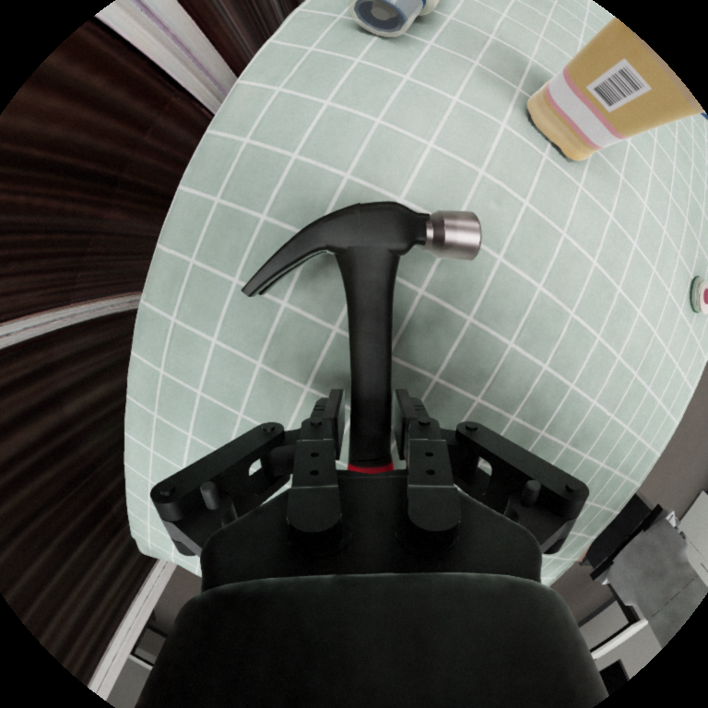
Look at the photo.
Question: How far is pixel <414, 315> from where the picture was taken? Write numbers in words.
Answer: one hundred eighty-five millimetres

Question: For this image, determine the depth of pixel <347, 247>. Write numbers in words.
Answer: one hundred twenty millimetres

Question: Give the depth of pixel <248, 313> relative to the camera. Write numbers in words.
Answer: one hundred ninety-one millimetres

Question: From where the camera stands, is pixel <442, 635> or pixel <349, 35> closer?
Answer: pixel <442, 635>

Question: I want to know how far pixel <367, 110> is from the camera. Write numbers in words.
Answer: one hundred forty-nine millimetres

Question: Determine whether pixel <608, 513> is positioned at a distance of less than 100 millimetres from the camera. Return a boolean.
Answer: false

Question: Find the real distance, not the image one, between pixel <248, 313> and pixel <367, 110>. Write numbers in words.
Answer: one hundred sixty-three millimetres

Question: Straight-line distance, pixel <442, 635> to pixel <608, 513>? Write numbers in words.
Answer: four hundred twenty-nine millimetres

